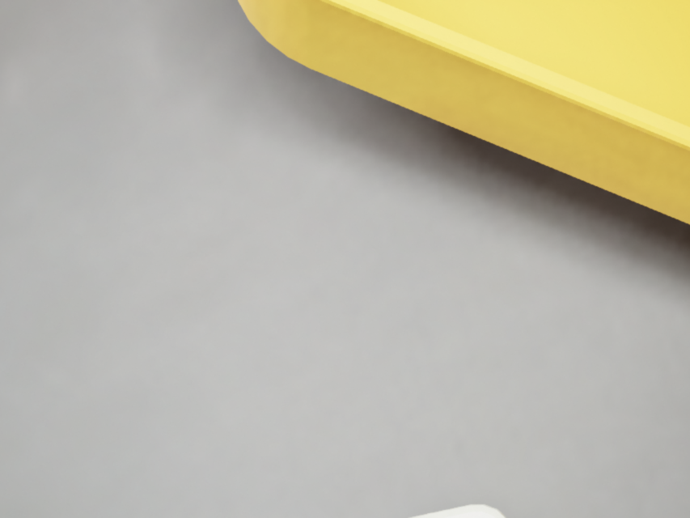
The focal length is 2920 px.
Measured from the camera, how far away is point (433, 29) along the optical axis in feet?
2.353

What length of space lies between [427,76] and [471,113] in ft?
0.061

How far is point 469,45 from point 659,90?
3.50 inches

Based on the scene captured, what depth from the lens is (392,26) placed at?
0.718 meters

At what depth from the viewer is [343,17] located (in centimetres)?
73.5

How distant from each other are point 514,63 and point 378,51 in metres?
0.046

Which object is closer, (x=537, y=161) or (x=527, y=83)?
(x=527, y=83)

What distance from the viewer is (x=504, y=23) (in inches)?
31.18

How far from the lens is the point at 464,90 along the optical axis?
74.6 cm

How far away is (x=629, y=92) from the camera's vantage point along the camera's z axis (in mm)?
786

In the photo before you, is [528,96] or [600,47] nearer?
[528,96]

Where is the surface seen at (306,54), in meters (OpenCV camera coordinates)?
(-0.010, -0.054, 0.771)

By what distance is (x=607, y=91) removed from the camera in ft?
2.577

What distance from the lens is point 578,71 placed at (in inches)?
31.00

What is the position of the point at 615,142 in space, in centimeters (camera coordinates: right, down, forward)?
(6.8, -2.9, 73.5)

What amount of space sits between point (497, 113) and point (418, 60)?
0.027m

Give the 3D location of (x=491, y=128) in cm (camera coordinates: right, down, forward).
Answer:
(3.8, -3.4, 76.3)

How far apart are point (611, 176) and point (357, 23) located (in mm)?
80

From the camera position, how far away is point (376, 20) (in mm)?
719
